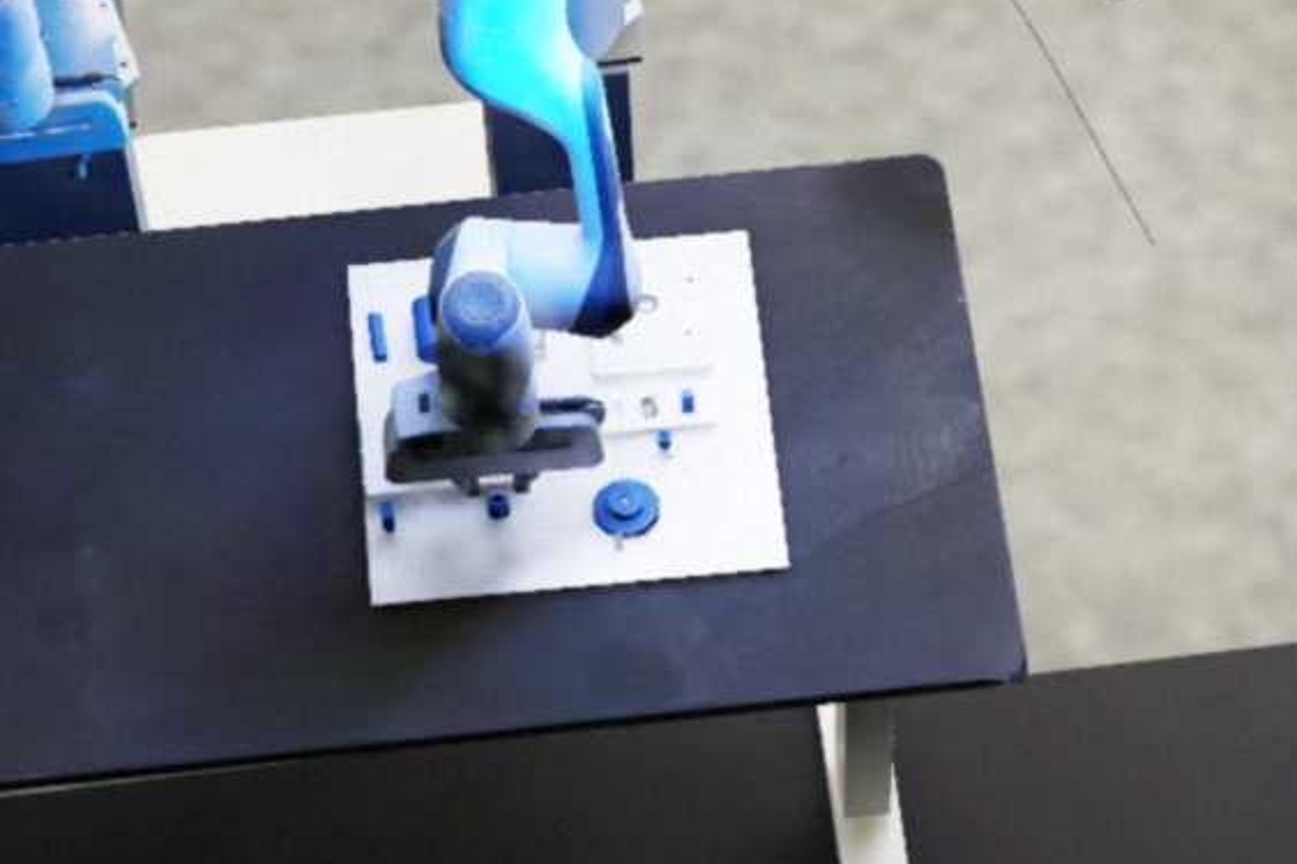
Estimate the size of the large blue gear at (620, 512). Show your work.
Real size: about 6.2 cm
Edge pixels: (603, 530), (648, 486)
Size in the image = sqrt((648 - 603)^2 + (530 - 486)^2) = 63 px
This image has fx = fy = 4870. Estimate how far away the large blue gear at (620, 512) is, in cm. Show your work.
Distance = focal length * real size / size in the image = 4870 * 6.2 / 63 = 479.3 cm
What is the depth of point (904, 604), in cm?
446.6
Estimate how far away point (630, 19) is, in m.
4.816
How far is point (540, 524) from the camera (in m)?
4.510
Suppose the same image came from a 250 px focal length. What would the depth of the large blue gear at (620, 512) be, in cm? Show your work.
Distance = focal length * real size / size in the image = 250 * 6.2 / 63 = 24.6 cm
